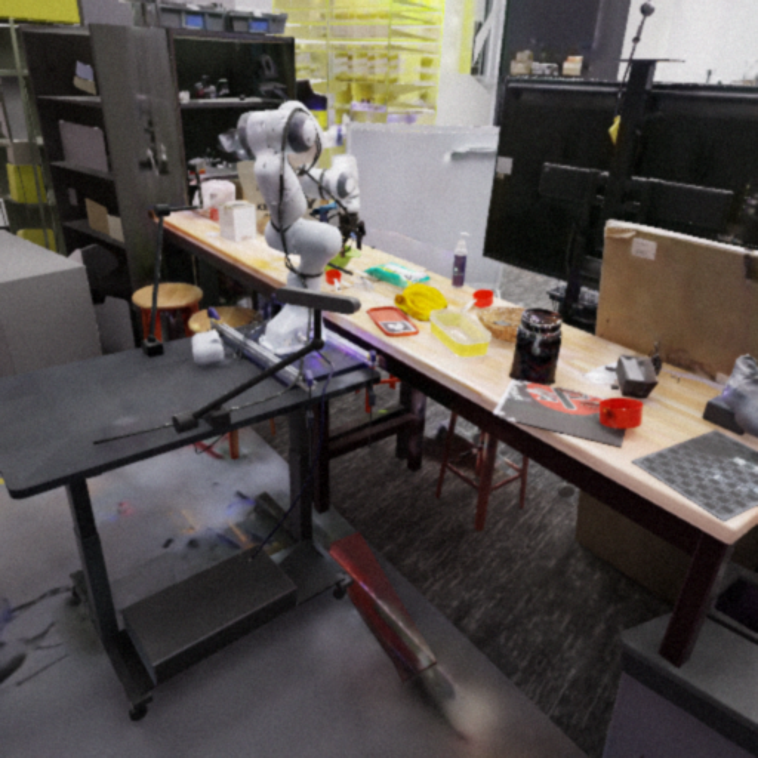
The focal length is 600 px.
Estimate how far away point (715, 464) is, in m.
1.300
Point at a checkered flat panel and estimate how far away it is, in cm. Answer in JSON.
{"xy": [733, 475], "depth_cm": 126.3}
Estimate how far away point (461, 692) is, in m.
1.876
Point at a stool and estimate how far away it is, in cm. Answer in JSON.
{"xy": [484, 474], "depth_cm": 241.9}
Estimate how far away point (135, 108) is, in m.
3.144
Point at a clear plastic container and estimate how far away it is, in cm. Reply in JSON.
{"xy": [473, 344], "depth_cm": 170.7}
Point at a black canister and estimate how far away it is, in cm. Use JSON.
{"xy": [533, 369], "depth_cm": 160.0}
